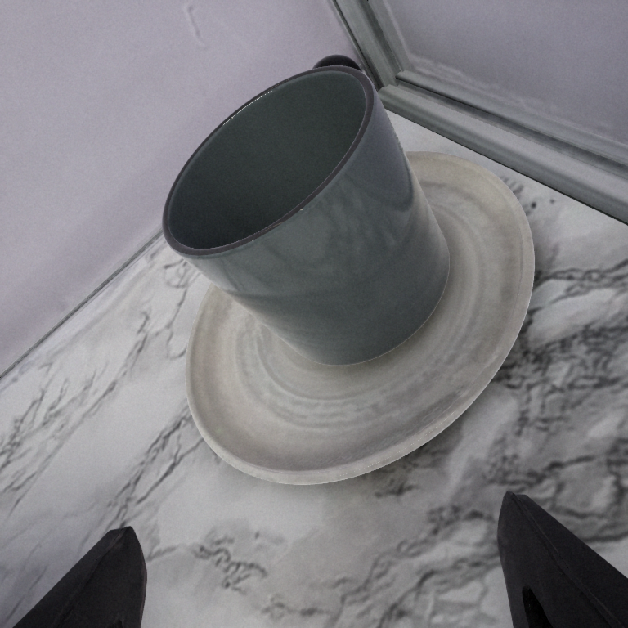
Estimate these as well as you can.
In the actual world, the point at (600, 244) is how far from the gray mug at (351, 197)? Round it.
Around 11 centimeters.
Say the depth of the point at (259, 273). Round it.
Looks like 17 centimeters.
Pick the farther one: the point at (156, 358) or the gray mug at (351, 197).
The point at (156, 358), I'd say.
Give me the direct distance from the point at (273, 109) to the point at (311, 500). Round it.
Around 17 centimeters, point to point.
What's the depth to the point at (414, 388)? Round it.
About 20 centimeters from the camera.
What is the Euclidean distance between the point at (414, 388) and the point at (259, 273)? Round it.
Close to 8 centimeters.
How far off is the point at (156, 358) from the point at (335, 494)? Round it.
Looks like 17 centimeters.
